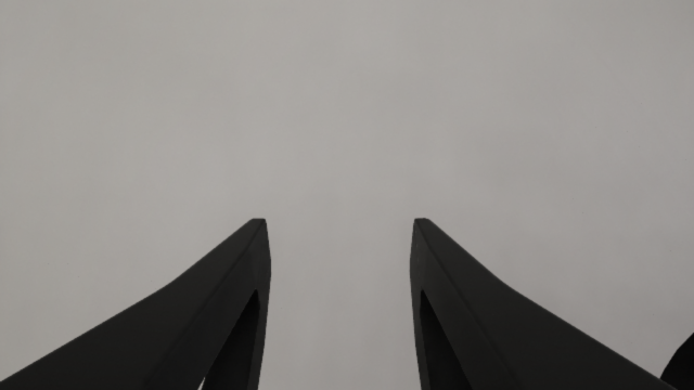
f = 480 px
| the point at (99, 375) depth | 5 cm |
| 3D distance between the point at (184, 340) and the point at (451, 256) | 4 cm |
| the point at (682, 380) / the point at (514, 295) distance | 96 cm |
| the point at (184, 340) compared to the point at (246, 381), nearer | the point at (184, 340) |
